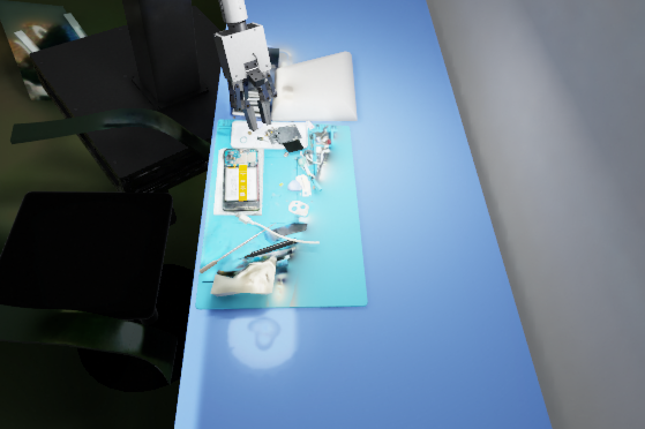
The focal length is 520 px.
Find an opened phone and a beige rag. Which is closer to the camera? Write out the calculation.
Opened phone: pixel (244, 165), depth ≈ 108.4 cm
Beige rag: pixel (250, 280), depth ≈ 89.6 cm
Depths: 89.6 < 108.4
Closer: beige rag
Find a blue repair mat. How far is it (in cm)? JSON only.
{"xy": [331, 219], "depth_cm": 104.9}
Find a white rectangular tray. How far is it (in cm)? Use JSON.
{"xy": [239, 132], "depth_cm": 115.4}
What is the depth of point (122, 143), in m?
1.459
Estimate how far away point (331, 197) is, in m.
1.084
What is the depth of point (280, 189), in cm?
107.4
